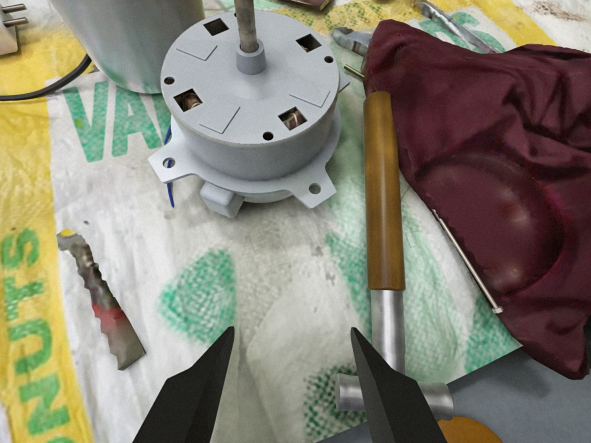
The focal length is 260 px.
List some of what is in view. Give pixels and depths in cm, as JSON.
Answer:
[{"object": "long spanner", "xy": [461, 32], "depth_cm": 28.8}, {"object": "grey motor", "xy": [229, 105], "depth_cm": 13.8}, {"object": "long thin metal bolt", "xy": [499, 308], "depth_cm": 19.0}, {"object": "hammer", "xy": [383, 183], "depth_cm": 19.4}, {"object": "black cord", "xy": [51, 87], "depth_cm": 22.5}]

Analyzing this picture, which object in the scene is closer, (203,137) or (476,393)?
(203,137)

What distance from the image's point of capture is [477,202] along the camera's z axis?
209mm

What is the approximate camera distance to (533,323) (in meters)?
0.19

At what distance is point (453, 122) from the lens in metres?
0.20

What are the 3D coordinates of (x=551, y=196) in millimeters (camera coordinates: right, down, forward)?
(191, -19, 194)

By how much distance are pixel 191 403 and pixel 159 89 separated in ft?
0.81

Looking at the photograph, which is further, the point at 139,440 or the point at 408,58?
the point at 408,58

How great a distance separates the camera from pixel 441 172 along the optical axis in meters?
0.22

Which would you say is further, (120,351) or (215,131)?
(120,351)

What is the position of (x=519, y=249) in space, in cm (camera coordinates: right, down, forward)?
(17.0, 2.2, 19.8)

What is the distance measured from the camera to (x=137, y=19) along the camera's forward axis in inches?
6.93

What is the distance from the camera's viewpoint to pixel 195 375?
0.262 feet

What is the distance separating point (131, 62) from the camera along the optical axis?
7.93 inches

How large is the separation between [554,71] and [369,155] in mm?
169

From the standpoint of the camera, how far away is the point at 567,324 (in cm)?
18.9

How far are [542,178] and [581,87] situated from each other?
92mm

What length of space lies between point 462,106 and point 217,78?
17.6 cm
